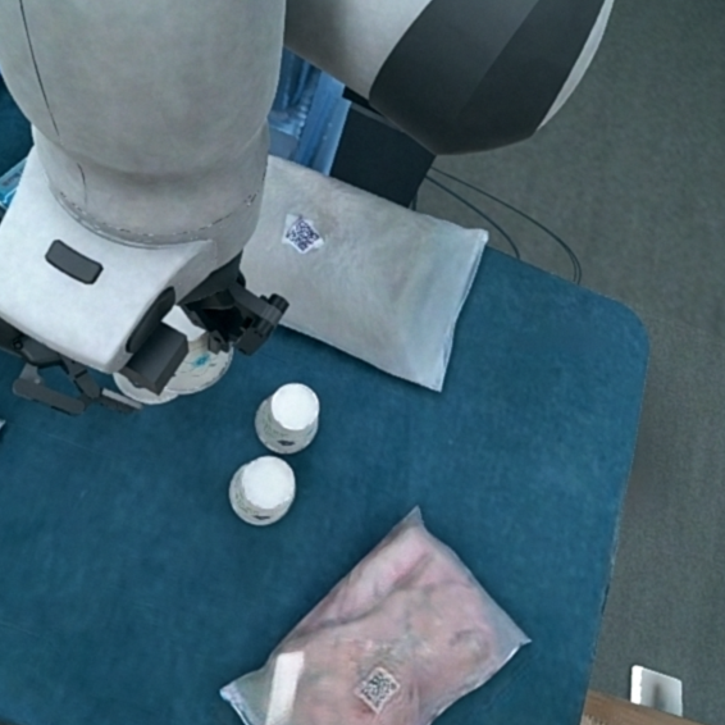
Could you figure out which of the paper cup at (295, 402) and point (223, 105) is farther away?
=> the paper cup at (295, 402)
the camera and the stacked white paper cups at (267, 502) less than 0.3 m apart?
=> no
Compute the depth of the frosted zip bag at (399, 630) in camera coordinates.
=> 0.683 m
Check: point (190, 286) nearer than 0.4 m to camera?
=> yes
Estimate the camera's range to point (379, 399).
=> 0.811 m
Depth estimate for point (301, 660), please.
=> 0.665 m
Along the viewing direction, how far away is point (197, 399)?
=> 0.764 m
How far from the frosted zip bag at (399, 630) is the stacked white paper cups at (267, 502)?
=> 0.191 m
